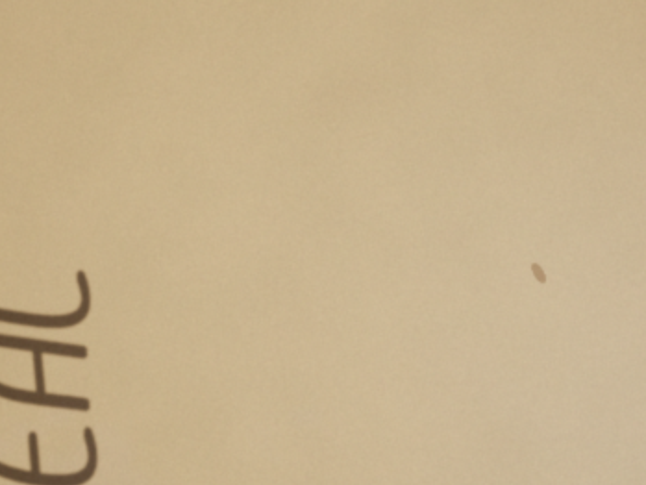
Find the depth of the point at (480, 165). 532 mm.
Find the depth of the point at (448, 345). 519 mm.
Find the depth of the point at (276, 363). 516 mm.
